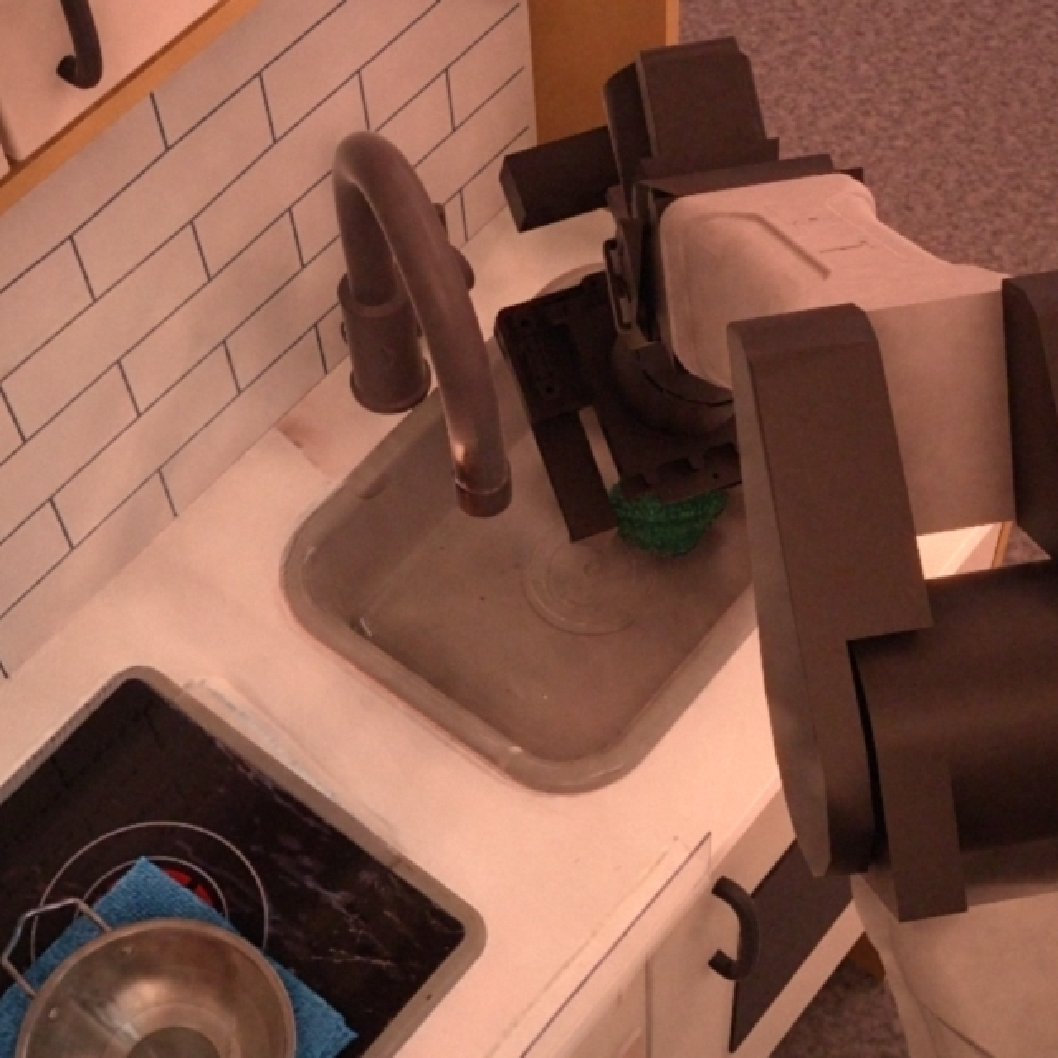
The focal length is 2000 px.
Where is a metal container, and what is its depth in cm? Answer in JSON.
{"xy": [106, 1009], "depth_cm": 72.6}
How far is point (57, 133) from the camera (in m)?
0.59
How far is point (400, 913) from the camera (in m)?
0.76
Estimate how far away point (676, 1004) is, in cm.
89.2
